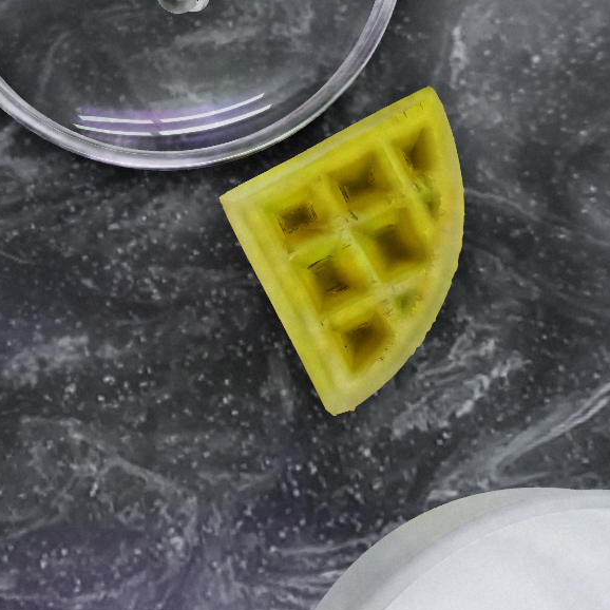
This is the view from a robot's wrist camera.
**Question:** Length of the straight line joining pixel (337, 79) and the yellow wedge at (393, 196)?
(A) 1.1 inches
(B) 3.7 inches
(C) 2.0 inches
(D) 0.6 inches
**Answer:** C

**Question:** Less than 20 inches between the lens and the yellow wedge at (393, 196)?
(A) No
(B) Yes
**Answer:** B

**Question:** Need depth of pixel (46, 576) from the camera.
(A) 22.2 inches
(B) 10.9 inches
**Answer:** B

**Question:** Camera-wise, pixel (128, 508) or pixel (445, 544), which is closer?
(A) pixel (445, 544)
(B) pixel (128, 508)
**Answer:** A

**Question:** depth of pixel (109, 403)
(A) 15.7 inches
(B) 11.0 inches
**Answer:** B

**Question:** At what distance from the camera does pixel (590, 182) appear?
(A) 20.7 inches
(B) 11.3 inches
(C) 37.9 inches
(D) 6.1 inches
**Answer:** B

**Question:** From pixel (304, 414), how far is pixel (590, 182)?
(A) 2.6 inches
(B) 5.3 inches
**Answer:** B

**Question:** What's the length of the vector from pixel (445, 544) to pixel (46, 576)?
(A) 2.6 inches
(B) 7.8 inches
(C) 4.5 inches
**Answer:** B

